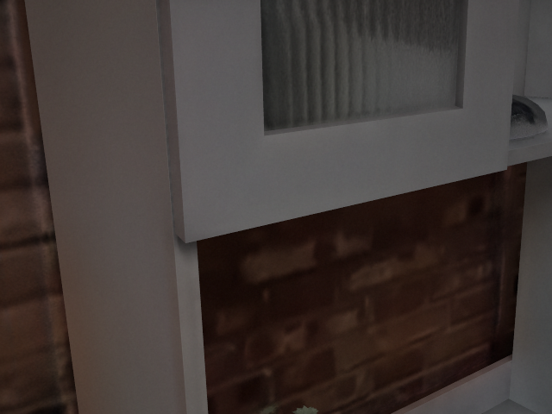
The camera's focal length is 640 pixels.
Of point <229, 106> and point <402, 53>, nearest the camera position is point <229, 106>.
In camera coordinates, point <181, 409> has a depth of forty-four centimetres.
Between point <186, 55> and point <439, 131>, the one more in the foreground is point <186, 55>.
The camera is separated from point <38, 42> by fifty-five centimetres.
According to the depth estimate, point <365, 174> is forty-six centimetres from the camera.
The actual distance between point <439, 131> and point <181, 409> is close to twenty-eight centimetres.
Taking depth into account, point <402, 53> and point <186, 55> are eighteen centimetres apart.
